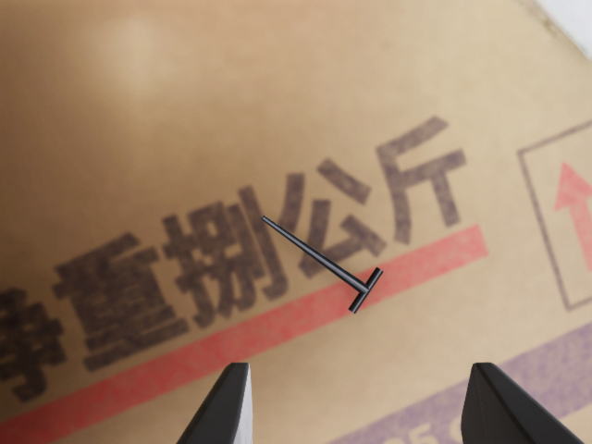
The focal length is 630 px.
Query: From the camera, how far is the black pin at pixel [364, 289]?
Result: 0.345m
Query: From the camera, how far is the surface at [252, 189]?
Result: 0.335m
Query: From the camera, how far is the surface at [456, 278]?
Result: 0.361m
Query: From the camera, how far is the surface at [50, 163]?
Result: 0.315m
Query: From the camera, how far is the surface at [199, 124]?
Result: 0.326m
